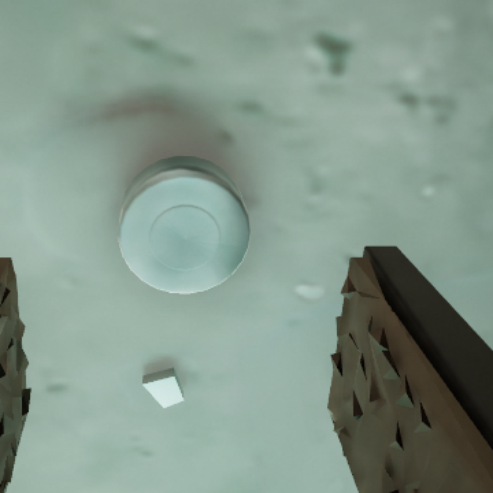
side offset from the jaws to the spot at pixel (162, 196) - Left 2 millimetres.
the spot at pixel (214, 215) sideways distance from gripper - Right 7 millimetres.
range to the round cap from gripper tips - 27 millimetres.
